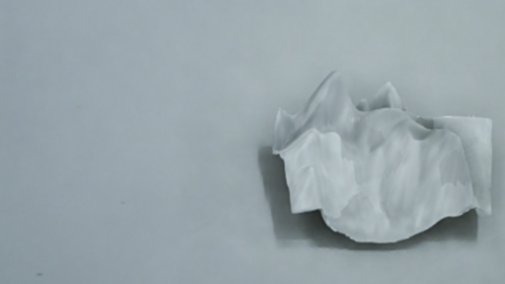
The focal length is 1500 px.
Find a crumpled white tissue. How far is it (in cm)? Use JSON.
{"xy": [379, 142], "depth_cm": 45.1}
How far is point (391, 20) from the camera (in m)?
0.517
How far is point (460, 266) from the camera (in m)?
0.446
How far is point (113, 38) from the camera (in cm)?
48.6
